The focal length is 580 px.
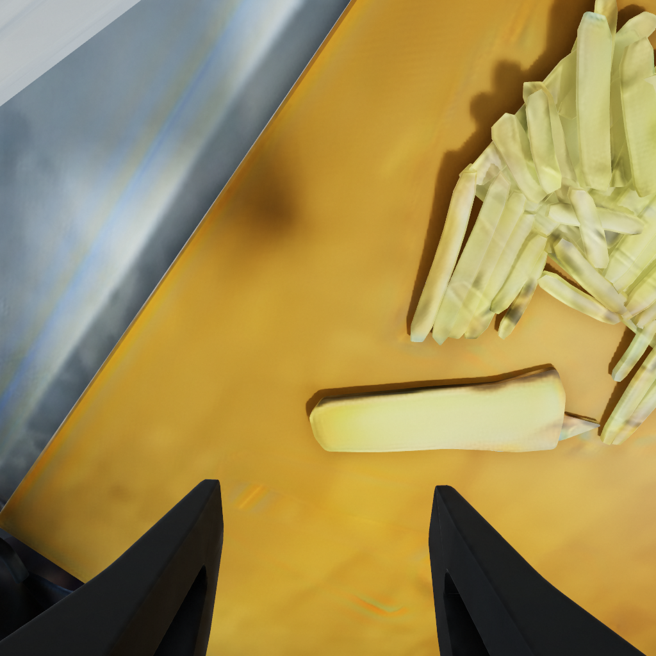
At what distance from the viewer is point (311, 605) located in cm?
22.8

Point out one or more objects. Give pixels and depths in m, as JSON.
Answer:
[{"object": "yellow food slice", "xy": [526, 410], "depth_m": 0.176}, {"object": "pale yellow strip", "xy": [595, 102], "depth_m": 0.133}]

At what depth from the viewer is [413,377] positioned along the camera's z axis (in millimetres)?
182

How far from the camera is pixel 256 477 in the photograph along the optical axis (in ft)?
0.679

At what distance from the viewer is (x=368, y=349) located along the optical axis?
18.1cm

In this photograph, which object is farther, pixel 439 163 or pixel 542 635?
pixel 439 163

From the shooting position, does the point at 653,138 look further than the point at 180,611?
Yes

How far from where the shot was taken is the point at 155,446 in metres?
0.208

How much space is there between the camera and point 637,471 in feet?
0.603

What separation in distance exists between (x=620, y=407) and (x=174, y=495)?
156mm

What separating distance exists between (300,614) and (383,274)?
0.146 metres

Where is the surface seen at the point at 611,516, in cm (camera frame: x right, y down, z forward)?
(9.4, 6.2, 19.1)

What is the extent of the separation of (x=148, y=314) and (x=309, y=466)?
0.075 m

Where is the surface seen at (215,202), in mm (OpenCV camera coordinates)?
(-33, -37, 170)

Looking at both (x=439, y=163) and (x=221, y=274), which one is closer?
(x=439, y=163)

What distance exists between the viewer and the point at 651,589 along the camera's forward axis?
20.1 cm

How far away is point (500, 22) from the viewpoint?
14.1 centimetres

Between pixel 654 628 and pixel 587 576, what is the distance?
3.3 cm
